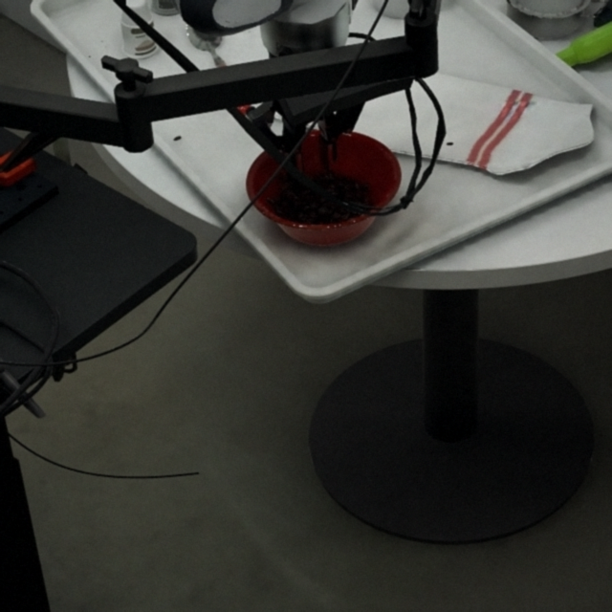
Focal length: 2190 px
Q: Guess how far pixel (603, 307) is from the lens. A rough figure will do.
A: The camera sees pixel (603, 307) at a depth of 3.3 m.
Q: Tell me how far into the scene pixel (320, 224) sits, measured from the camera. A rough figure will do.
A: The distance from the camera to pixel (320, 224) comes out to 2.3 m.
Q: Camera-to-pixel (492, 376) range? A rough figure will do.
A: Measured from the camera, pixel (492, 376) is 3.1 m away.
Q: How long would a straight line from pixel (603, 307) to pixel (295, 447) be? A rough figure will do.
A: The distance of pixel (603, 307) from pixel (295, 447) is about 0.5 m.
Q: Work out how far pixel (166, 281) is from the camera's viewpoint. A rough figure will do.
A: Pixel (166, 281) has a depth from the camera of 2.0 m.
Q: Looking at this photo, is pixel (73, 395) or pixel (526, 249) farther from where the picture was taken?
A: Depth comparison of pixel (73, 395) and pixel (526, 249): the farther is pixel (73, 395).
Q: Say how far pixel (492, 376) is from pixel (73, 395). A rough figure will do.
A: distance from pixel (492, 376) to pixel (73, 395) is roughly 0.6 m
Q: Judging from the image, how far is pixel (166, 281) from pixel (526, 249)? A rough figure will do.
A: The estimated distance from pixel (526, 249) to pixel (166, 281) is 0.4 m.
